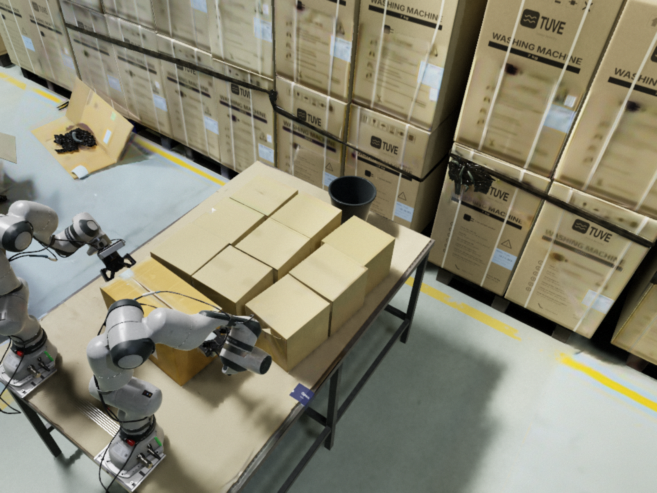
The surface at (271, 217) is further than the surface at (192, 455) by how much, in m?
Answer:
0.62 m
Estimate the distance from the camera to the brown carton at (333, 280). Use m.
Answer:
2.37 m
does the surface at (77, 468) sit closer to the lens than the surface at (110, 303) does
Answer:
no
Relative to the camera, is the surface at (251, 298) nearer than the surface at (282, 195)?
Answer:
yes
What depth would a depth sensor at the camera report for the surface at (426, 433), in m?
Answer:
3.12 m
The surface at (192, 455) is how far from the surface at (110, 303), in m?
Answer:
0.73 m
